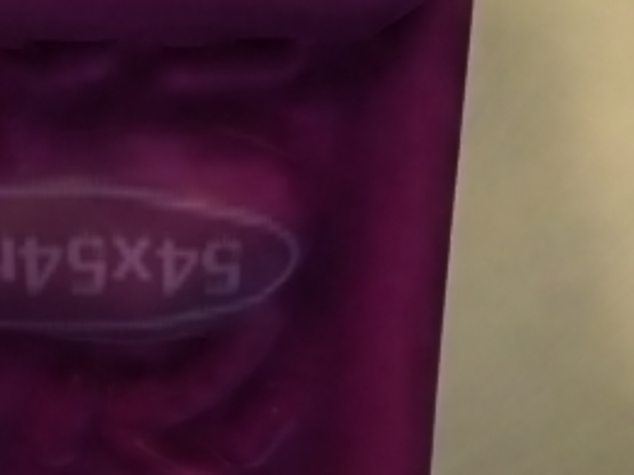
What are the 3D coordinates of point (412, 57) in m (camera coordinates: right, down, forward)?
(0.007, -0.013, 0.116)

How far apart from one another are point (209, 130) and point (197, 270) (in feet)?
0.04

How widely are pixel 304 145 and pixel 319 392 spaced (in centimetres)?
2.1

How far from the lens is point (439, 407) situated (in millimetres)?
391

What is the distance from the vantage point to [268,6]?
112 mm

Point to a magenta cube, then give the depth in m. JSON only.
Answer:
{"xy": [57, 375], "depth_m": 0.123}

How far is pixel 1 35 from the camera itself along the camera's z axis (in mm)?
111

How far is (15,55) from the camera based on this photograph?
0.11m

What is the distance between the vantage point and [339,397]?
0.424ft

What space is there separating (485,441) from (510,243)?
0.178 feet

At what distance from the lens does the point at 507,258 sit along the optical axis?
0.38m

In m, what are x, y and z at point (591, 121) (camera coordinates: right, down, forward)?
(0.060, -0.026, 0.363)

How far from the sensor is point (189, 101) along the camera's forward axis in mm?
117

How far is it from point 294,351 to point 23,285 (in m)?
0.02

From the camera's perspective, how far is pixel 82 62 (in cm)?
11.3
